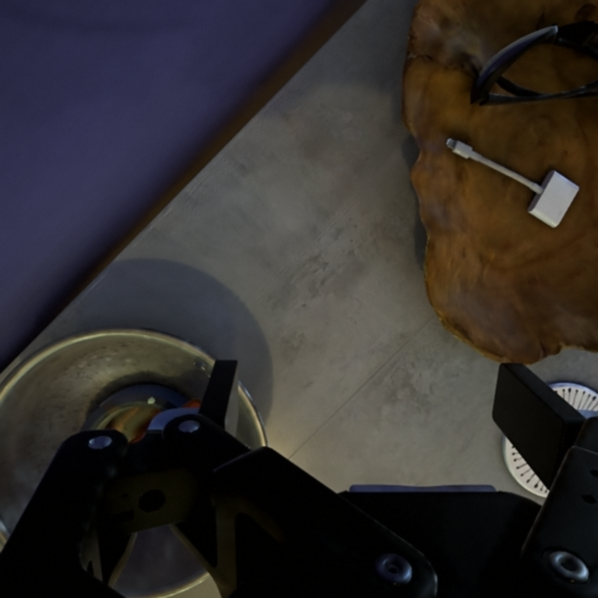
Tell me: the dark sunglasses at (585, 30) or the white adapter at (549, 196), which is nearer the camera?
The dark sunglasses
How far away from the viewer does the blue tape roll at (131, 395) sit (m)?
~0.37 m
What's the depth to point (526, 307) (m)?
~0.39 m
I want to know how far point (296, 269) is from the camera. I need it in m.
~0.40 m
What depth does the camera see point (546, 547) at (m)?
~0.07 m
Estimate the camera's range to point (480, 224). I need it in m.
~0.39 m
